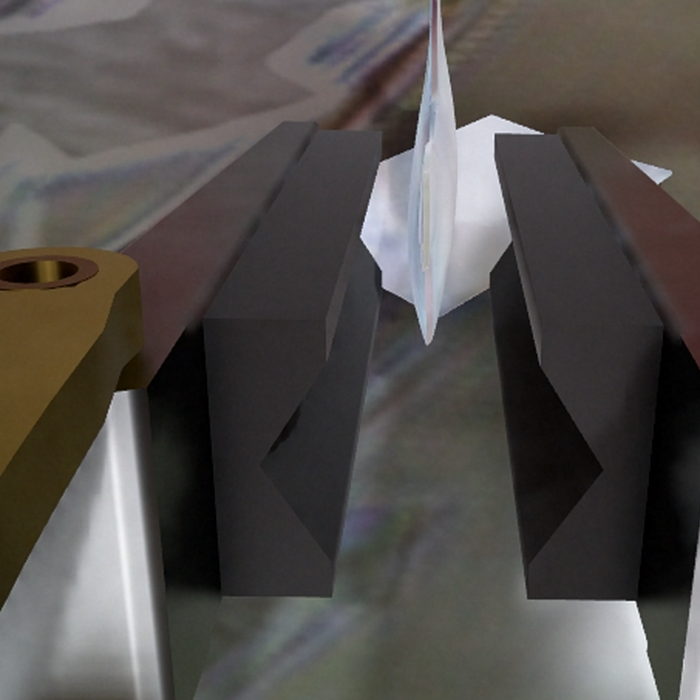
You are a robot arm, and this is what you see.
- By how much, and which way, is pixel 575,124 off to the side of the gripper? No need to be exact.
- 2 centimetres right
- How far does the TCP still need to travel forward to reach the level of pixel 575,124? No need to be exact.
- 3 centimetres
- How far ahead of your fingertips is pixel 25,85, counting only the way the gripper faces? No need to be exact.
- 3 centimetres
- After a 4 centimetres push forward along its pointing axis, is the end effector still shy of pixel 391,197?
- no
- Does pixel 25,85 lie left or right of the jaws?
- left
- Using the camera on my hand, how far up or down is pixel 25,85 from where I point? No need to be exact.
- 1 centimetre up
